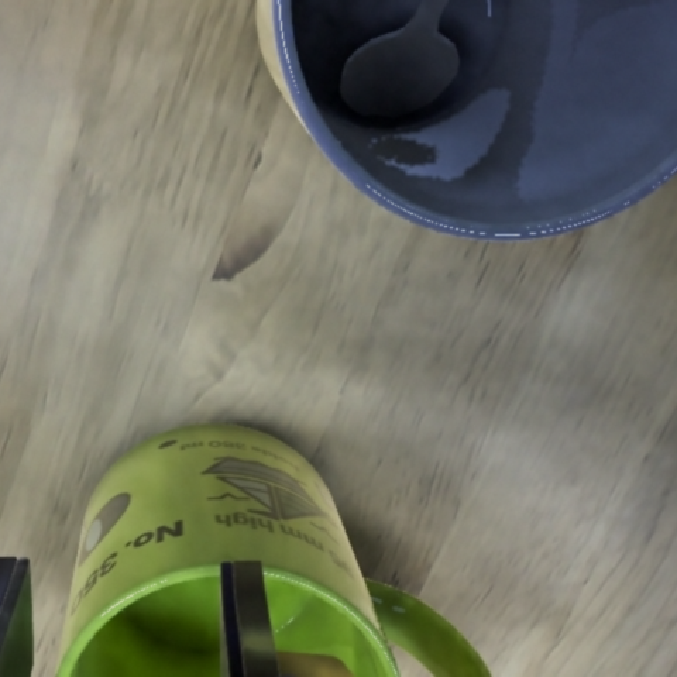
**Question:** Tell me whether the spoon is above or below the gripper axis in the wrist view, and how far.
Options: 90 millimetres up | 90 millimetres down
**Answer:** 90 millimetres up

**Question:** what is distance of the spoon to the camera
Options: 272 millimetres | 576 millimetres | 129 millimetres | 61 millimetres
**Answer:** 272 millimetres

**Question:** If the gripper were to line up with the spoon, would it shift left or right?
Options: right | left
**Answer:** right

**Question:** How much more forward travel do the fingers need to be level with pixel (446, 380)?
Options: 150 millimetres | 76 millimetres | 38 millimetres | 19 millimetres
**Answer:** 150 millimetres

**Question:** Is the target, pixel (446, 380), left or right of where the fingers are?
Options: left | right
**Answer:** right

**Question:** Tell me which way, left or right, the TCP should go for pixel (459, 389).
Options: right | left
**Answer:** right

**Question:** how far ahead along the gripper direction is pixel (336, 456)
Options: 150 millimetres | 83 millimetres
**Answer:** 150 millimetres

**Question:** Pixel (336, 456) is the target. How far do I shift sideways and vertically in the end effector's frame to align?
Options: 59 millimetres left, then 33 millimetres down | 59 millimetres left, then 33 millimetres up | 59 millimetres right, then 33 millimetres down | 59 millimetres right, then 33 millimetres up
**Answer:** 59 millimetres right, then 33 millimetres down

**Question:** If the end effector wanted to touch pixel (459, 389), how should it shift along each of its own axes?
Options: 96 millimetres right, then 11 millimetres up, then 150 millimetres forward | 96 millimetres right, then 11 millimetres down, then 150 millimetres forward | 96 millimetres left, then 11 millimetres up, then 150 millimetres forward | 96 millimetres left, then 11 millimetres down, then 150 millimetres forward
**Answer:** 96 millimetres right, then 11 millimetres down, then 150 millimetres forward

